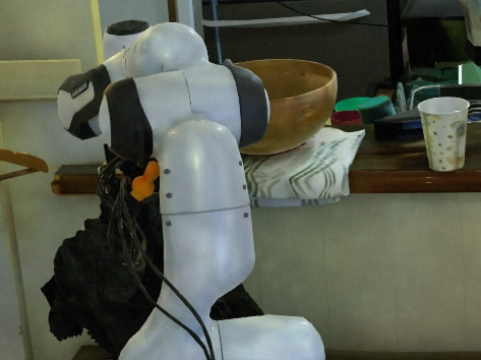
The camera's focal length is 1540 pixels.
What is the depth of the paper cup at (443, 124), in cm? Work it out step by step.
Physical span ≈ 13.3 cm
Edges: (443, 97), (443, 171)
Span in the image = 171 - 97 = 74 px
Distance from the camera = focal length · physical span / span in the image = 1540 · 13.3 / 74 = 276.8 cm
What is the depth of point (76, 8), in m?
2.74
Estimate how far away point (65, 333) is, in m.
2.51
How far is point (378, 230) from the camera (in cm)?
279.2
